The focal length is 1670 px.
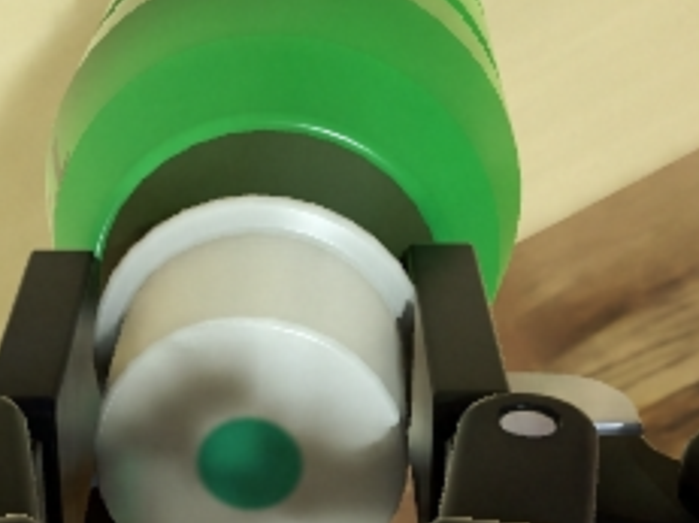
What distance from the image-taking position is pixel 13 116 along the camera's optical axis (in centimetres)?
39.8

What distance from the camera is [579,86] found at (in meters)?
0.396

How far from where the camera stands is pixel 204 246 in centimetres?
16.8

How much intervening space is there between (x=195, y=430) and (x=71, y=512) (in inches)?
0.59

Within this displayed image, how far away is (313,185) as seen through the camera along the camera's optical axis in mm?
179

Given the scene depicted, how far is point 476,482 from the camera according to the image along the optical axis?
132 mm

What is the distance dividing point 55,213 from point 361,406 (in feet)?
0.200

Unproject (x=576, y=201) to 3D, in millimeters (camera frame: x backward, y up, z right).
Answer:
(-410, 15, 55)

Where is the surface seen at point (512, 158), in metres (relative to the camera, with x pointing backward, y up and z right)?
(-0.210, 0.013, 0.020)

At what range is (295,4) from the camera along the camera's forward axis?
196mm

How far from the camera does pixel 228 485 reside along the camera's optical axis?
158 mm

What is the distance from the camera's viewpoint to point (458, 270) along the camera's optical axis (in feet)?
0.575

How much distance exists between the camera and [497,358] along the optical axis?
0.515ft

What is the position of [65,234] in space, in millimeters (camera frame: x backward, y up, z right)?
(-196, 3, -34)
